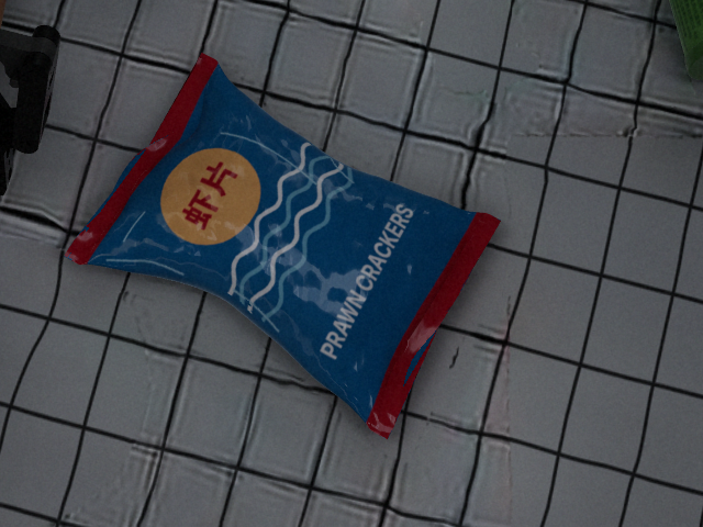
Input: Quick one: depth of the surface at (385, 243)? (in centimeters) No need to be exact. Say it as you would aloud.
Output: Seventy-eight centimetres.
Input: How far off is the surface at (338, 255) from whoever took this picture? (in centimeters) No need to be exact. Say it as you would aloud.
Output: Seventy-seven centimetres.
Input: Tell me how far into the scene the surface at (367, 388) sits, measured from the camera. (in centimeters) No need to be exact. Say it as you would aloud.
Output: Seventy-eight centimetres.
